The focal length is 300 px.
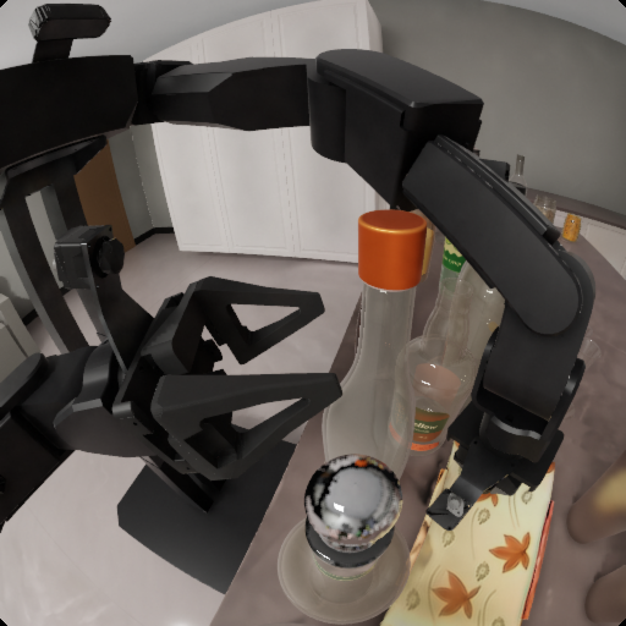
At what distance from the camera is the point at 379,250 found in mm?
120

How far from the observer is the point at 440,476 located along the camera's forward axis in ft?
0.915

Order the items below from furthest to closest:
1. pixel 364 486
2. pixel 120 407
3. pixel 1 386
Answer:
pixel 1 386, pixel 120 407, pixel 364 486

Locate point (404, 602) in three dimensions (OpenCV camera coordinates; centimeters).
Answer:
(8.4, 26.8, 17.8)

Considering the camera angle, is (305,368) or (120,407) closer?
(120,407)

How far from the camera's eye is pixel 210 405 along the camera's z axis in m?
0.112

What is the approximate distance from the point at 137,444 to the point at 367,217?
0.179m

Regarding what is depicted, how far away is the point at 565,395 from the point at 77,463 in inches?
74.85

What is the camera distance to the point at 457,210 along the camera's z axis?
169 millimetres

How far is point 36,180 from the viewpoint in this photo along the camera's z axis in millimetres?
278

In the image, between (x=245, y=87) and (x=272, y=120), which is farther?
(x=272, y=120)

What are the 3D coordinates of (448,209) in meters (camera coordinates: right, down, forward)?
(0.088, -0.067, 0.174)

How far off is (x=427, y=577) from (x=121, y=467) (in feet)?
4.988

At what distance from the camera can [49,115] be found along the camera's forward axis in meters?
0.191

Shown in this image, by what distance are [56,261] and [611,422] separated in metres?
0.662

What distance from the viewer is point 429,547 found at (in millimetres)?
223

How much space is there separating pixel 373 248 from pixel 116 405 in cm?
13.5

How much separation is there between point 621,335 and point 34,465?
3.225 feet

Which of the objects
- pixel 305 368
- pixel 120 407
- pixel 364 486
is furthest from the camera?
pixel 305 368

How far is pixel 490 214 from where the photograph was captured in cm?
15.1

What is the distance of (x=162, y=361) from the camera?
140 millimetres

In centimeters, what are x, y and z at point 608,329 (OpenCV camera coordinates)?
(68.3, 3.8, 45.7)

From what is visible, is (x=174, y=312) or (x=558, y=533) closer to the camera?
(x=174, y=312)
